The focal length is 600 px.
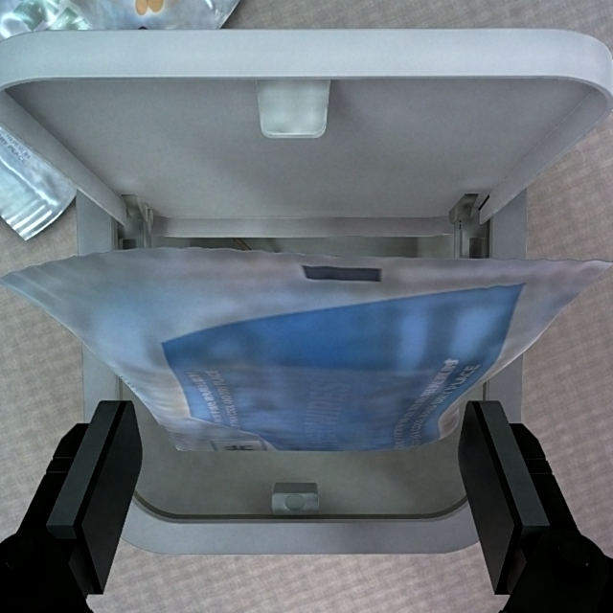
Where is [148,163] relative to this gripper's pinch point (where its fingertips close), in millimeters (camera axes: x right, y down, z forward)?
(-40, -65, 6)

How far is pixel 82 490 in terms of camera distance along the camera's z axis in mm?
119

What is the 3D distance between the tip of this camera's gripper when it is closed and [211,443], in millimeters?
25

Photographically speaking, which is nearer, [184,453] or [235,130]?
[235,130]

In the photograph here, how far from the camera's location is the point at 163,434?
0.888ft

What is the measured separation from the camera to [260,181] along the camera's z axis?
17.3 cm

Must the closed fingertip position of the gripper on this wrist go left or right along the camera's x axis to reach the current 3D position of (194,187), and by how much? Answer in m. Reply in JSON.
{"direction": "left", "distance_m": 0.031}

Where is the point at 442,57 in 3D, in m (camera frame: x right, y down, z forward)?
(0.022, -0.040, 0.098)

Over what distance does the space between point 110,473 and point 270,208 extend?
0.342 ft

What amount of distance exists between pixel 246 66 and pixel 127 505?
10.1cm

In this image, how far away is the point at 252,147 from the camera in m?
0.147

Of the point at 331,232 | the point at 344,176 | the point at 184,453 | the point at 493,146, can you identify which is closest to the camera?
the point at 493,146

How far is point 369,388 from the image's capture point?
10.4 cm

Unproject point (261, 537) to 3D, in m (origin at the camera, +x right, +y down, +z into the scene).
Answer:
(-0.015, 0.076, 0.197)

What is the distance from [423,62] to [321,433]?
82 mm

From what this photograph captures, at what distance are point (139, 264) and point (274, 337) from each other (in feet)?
0.075

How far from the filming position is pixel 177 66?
98mm

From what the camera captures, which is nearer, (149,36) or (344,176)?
(149,36)

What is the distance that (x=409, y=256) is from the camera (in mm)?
349

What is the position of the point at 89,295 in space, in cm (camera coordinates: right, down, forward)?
(-3.0, -0.2, 8.5)

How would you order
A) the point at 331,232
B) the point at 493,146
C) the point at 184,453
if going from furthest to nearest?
the point at 184,453, the point at 331,232, the point at 493,146

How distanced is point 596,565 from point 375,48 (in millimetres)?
95

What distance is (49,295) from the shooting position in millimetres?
86

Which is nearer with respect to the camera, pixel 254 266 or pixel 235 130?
pixel 254 266

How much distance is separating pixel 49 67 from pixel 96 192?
72mm

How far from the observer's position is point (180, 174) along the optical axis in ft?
0.548

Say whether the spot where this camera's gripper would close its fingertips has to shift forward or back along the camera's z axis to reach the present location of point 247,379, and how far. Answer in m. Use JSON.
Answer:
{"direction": "back", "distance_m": 0.050}
